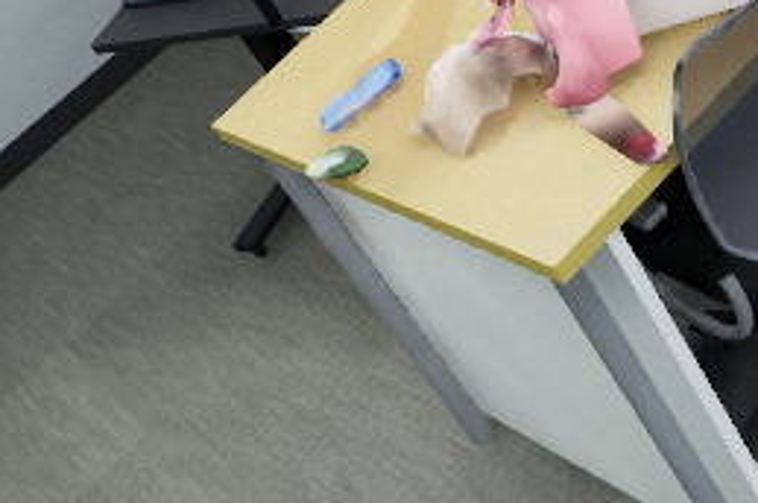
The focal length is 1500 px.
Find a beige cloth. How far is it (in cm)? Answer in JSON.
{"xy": [466, 80], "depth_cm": 206.0}
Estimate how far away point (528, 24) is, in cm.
224.2
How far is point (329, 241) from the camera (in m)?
2.620
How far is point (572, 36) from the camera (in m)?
1.990
